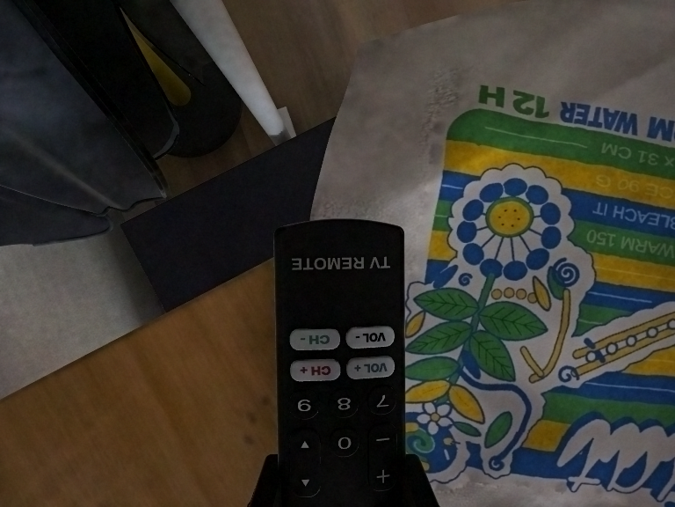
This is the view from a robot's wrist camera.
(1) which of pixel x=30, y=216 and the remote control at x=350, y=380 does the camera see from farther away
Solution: pixel x=30, y=216
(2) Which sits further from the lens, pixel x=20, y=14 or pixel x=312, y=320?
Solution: pixel x=20, y=14
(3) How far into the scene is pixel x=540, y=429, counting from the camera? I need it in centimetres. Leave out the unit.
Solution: 17.0
